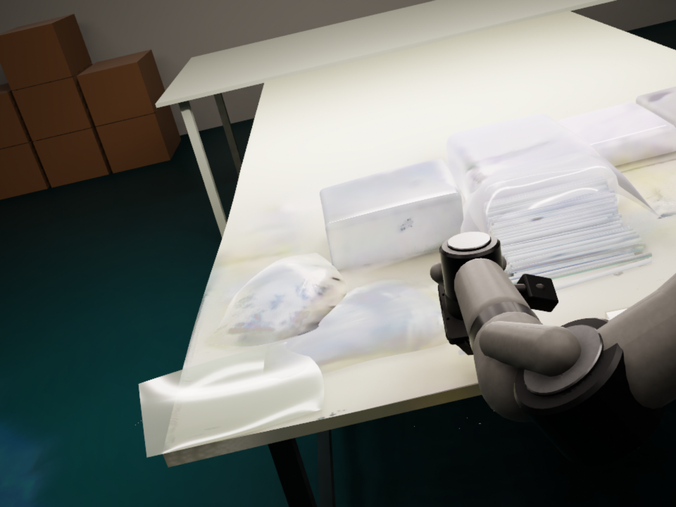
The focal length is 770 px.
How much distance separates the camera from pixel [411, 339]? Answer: 1101mm
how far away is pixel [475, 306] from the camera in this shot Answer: 674mm
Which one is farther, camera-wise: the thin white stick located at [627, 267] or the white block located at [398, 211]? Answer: the white block
